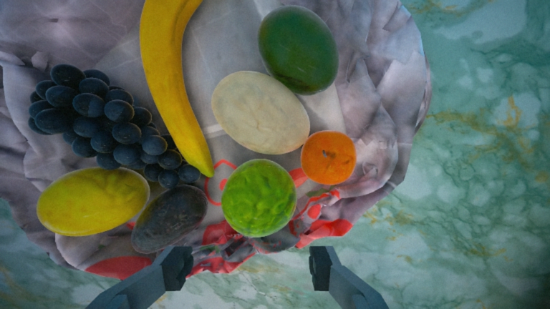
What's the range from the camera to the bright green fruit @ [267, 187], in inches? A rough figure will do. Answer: 5 in.
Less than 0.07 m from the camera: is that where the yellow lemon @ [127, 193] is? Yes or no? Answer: No.
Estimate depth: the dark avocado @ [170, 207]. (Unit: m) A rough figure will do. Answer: 0.15 m.
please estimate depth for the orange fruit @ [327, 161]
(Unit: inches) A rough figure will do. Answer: 6 in.
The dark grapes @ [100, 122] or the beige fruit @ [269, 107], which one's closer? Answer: The beige fruit.
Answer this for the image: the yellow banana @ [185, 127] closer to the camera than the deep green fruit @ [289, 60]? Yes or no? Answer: No.
